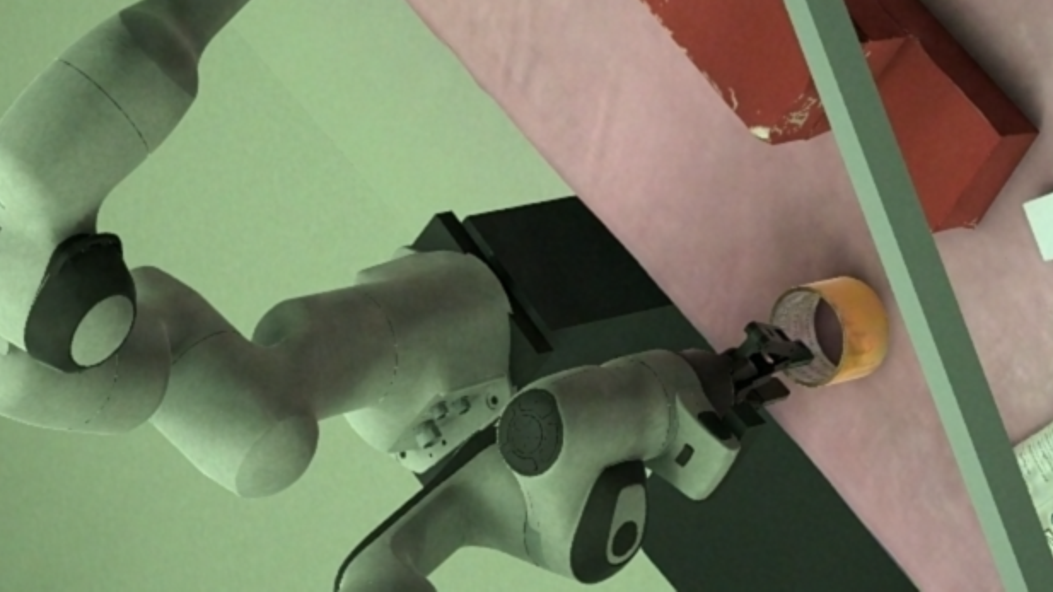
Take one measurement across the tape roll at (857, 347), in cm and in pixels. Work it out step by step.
True span ≈ 8.8 cm
Edge pixels: (818, 281), (842, 382)
Span in pixels = sqrt((842 - 818)^2 + (382 - 281)^2) = 104 px
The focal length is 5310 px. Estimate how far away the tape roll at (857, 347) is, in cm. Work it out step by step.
Depth = focal length * true span / span in pixels = 5310 * 8.8 / 104 = 449.3 cm
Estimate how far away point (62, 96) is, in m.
4.263
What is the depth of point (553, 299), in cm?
486.3
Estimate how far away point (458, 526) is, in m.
4.407
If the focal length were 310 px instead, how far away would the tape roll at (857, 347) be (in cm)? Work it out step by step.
Depth = focal length * true span / span in pixels = 310 * 8.8 / 104 = 26.2 cm
